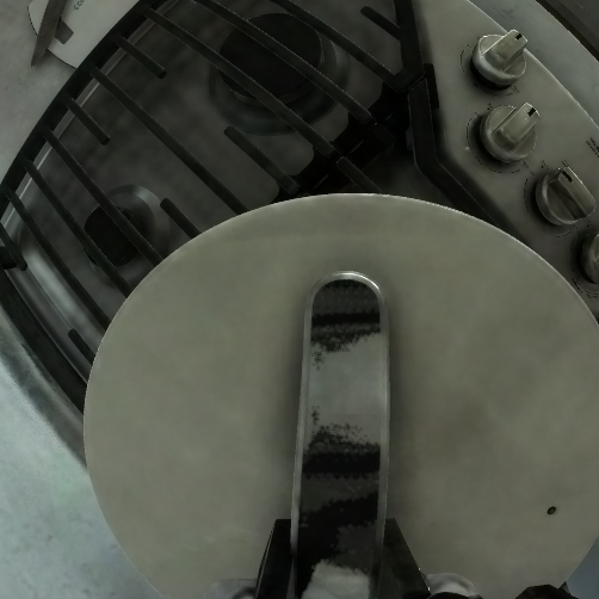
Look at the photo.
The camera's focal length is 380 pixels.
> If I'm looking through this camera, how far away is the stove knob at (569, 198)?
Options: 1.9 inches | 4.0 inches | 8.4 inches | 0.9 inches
8.4 inches
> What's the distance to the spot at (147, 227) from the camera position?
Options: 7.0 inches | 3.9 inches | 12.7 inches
12.7 inches
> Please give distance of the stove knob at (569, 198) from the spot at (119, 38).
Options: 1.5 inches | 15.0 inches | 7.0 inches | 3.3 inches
15.0 inches
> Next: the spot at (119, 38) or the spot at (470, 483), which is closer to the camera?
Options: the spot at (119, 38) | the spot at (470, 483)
the spot at (470, 483)
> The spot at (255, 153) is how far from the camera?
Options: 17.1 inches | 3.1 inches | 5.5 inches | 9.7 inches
9.7 inches
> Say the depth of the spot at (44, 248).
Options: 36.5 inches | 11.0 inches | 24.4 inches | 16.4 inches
11.0 inches
